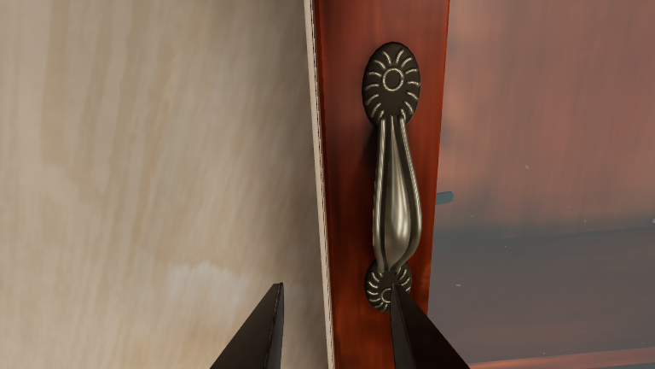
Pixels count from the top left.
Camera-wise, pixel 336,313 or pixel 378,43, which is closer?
Pixel 378,43.
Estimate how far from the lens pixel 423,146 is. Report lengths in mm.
Approximately 116 mm.
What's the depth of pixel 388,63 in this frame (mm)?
Approximately 104 mm.
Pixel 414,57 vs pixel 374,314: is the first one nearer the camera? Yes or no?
Yes.
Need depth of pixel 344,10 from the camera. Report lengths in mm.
Approximately 100 mm.
